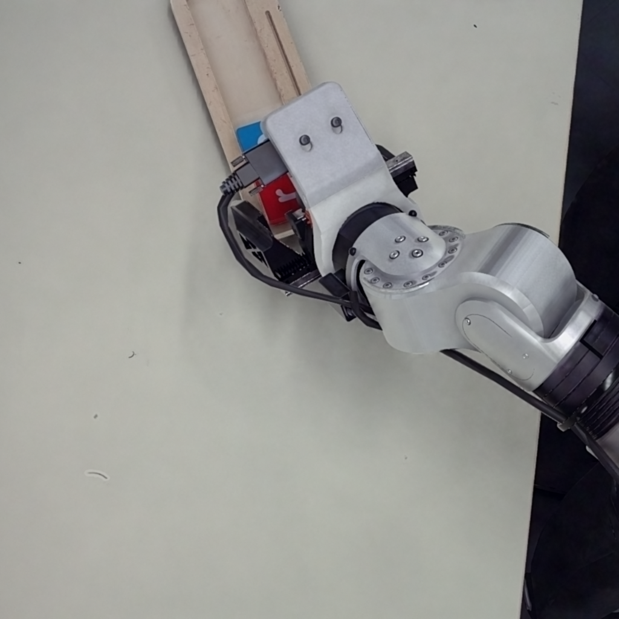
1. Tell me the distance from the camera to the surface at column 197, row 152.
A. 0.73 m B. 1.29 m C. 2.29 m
B. 1.29 m
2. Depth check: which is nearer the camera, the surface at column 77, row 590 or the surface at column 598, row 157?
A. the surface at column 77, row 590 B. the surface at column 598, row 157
A. the surface at column 77, row 590
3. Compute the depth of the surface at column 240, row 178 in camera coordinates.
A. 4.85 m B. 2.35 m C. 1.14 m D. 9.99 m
C. 1.14 m
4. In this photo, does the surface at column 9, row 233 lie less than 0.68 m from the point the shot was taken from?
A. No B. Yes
A. No
